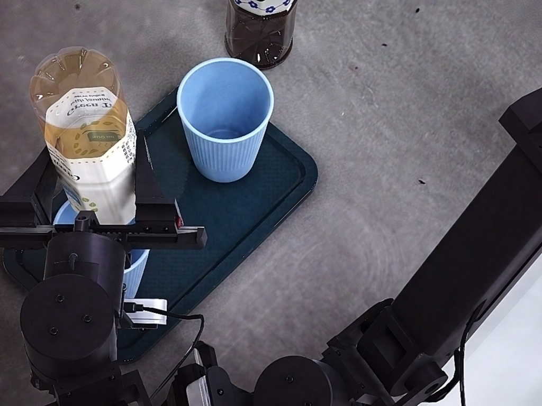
**Question:** Does the blue cup located at 222,105 sit beyond the 300 centimetres mark from the camera? Yes or no?
**Answer:** no

**Question:** At what distance from the camera does point 0,156 appear? No need to be exact. Say it as you would aloud.
**Answer:** one hundred fifty-seven centimetres

**Question:** is point 222,306 further away than 100 centimetres from cam
Yes or no?
**Answer:** yes

**Question:** How far is point 300,278 located from point 222,306? No need to be exact. Say it as you would aloud.
**Answer:** seven centimetres

**Question:** What's the depth of point 73,372 in this frame? No need to be exact. Say it as you would aloud.
**Answer:** one hundred sixteen centimetres

**Question:** Looking at this photo, what's the depth of point 300,278? No need to be exact. Say it as you would aloud.
**Answer:** one hundred fifty-three centimetres

